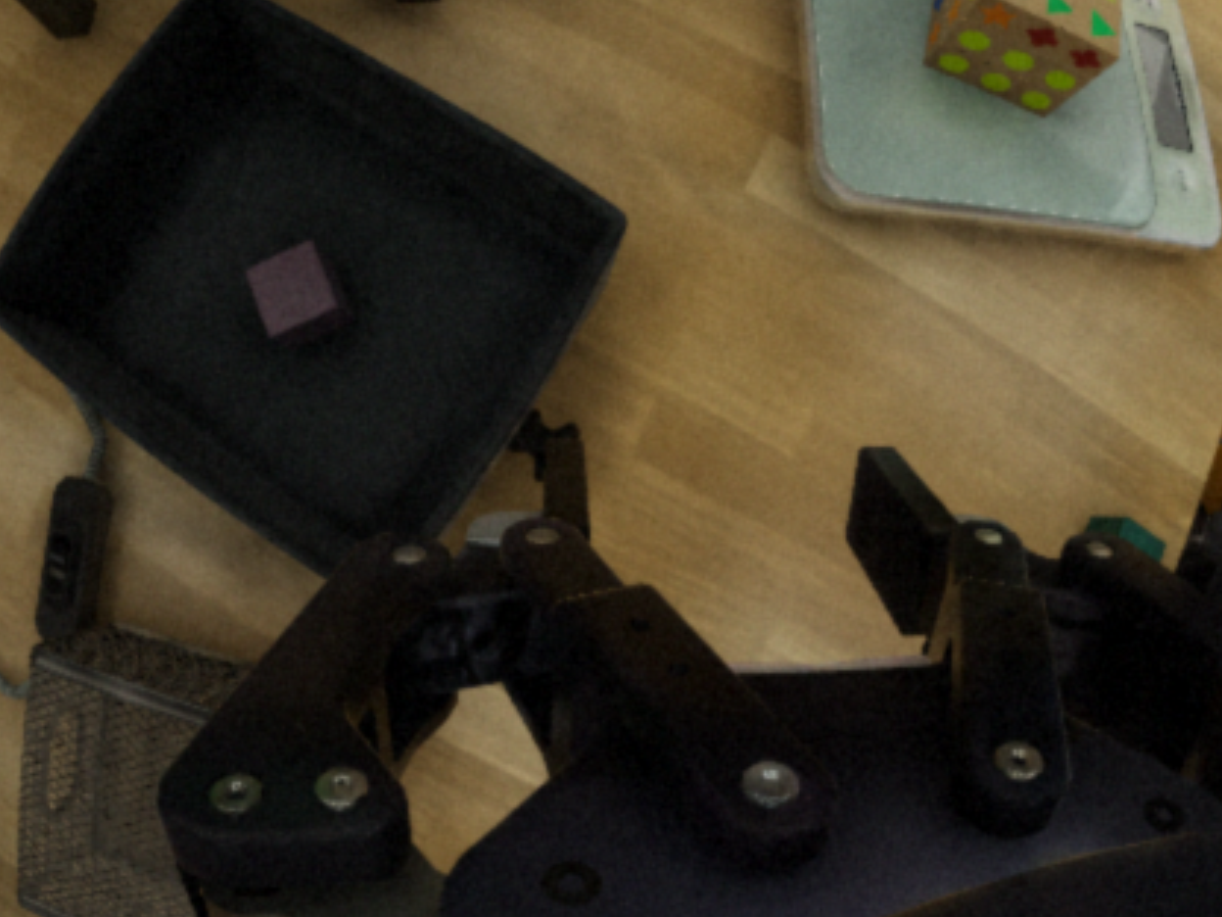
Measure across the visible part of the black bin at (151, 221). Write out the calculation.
True size ≈ 13.3 cm
Edges: (190, 484), (454, 103)
Size in the image = √((454 - 190)² + (484 - 103)²) = 464 px
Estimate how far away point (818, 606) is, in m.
0.290
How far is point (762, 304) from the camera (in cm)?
30.3
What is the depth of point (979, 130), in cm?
28.6
